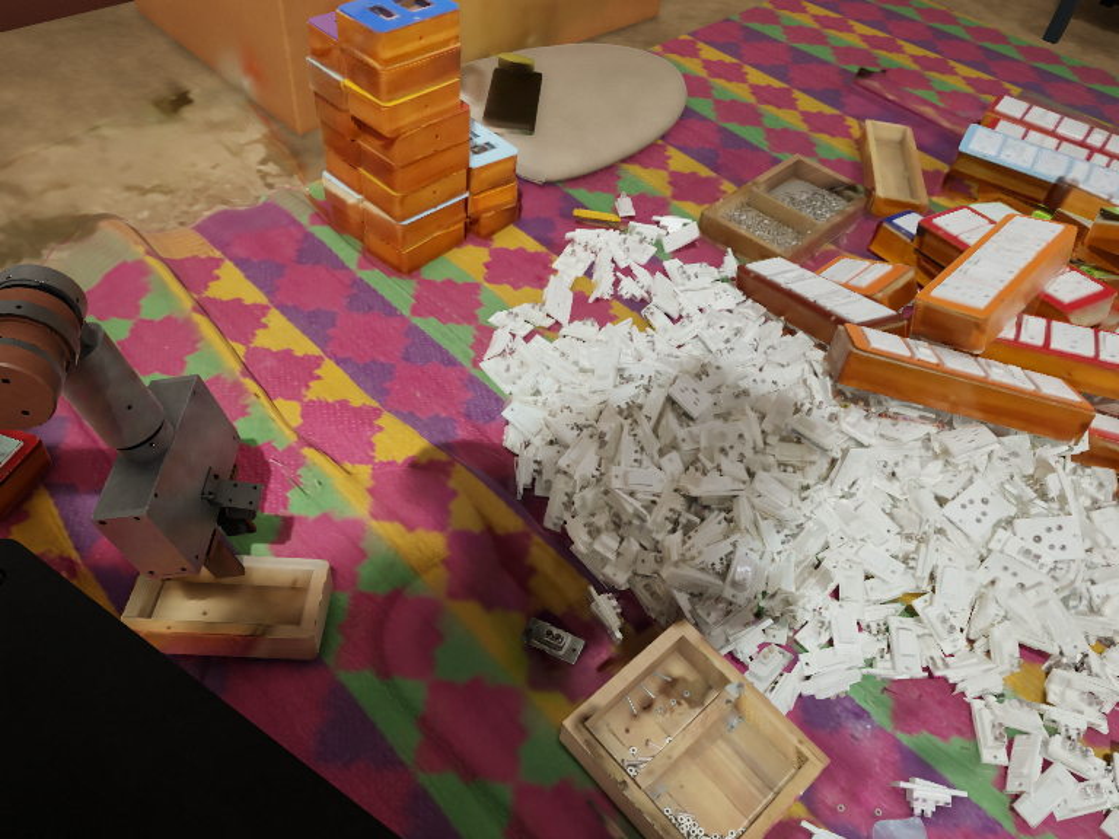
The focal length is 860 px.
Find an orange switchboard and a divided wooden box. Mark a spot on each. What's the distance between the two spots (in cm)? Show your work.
Orange switchboard: pixel (991, 277), depth ≈ 92.2 cm
Divided wooden box: pixel (668, 782), depth ≈ 70.3 cm
Gap in the image plane ≈ 58.8 cm
Depth gap = 92.2 − 70.3 = 21.9 cm
Total distance = √(gap in the image plane² + depth gap²) = √(58.8² + 21.9²) = 62.7 cm
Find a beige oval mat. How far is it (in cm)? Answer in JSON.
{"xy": [618, 83], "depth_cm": 146.9}
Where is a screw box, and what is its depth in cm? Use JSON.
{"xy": [756, 225], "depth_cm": 126.8}
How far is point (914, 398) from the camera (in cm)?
87.9
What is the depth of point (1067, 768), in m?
0.748
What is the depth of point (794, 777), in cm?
68.0
